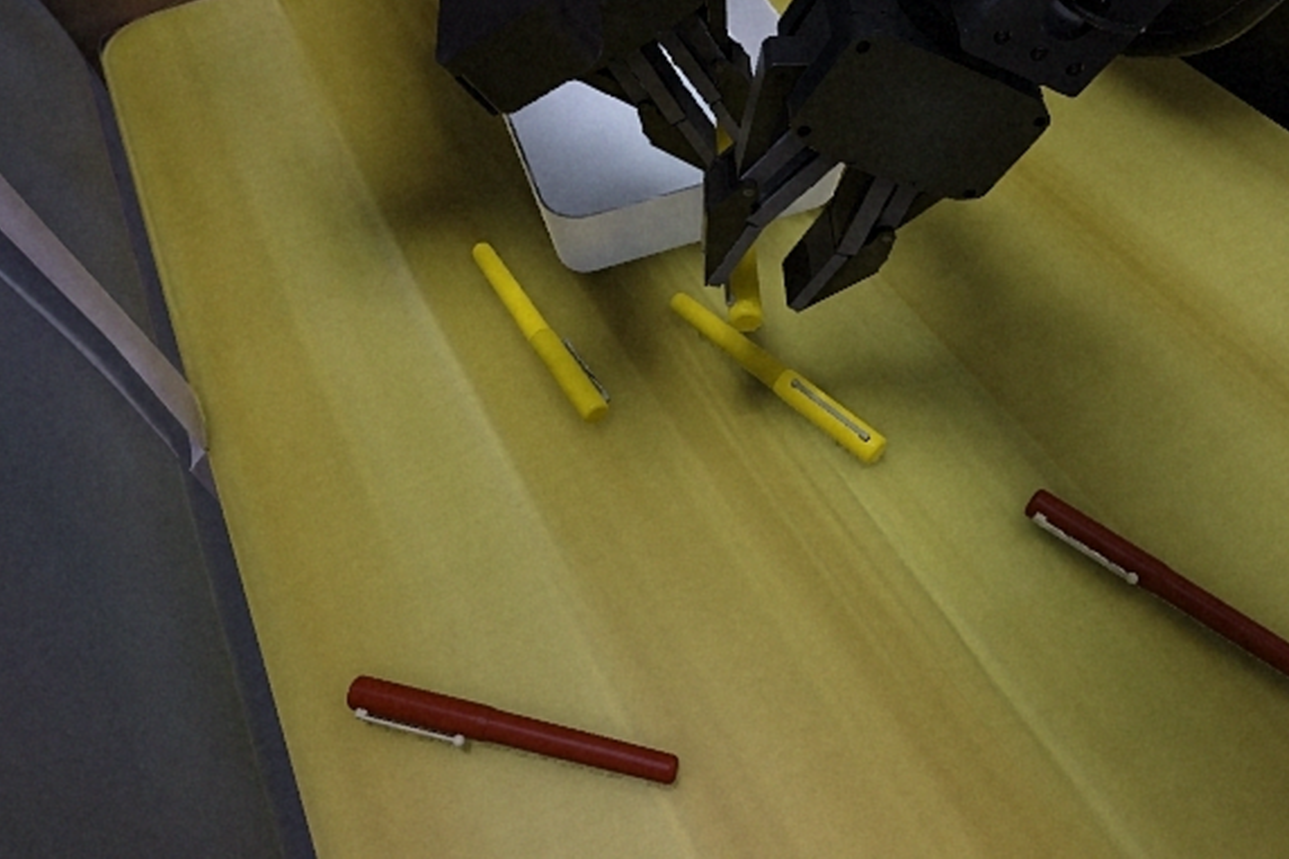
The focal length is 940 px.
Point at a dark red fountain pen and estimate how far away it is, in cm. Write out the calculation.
Location: (532, 736)
Edges: (486, 724), (678, 771)
Size in pixels = sqrt((678 - 486)**2 + (771 - 724)**2) = 198 px
Real size ~ 7.9 cm
Depth = focal length * real size / size in pixels = 940 * 7.9 / 198 = 37.5 cm
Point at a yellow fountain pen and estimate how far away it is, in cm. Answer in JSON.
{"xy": [523, 316], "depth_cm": 50.3}
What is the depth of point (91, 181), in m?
0.564
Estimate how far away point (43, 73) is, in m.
0.586
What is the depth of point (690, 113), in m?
0.451
